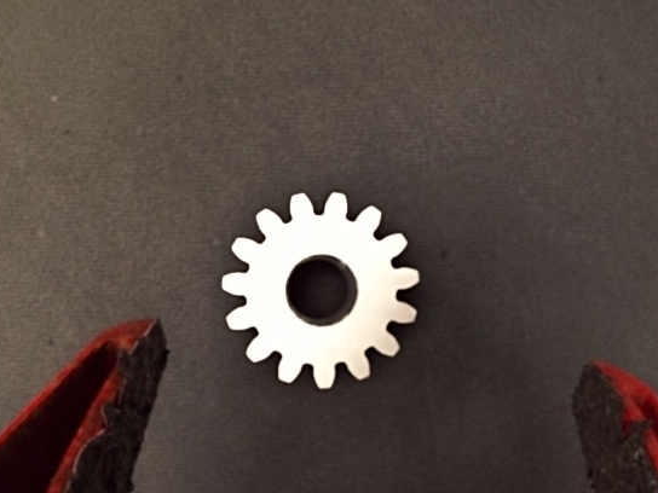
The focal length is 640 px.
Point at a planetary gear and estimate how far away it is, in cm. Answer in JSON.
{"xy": [275, 257], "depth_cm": 13.4}
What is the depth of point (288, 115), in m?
0.165
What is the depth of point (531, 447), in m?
0.153
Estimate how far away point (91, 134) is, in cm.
16.2
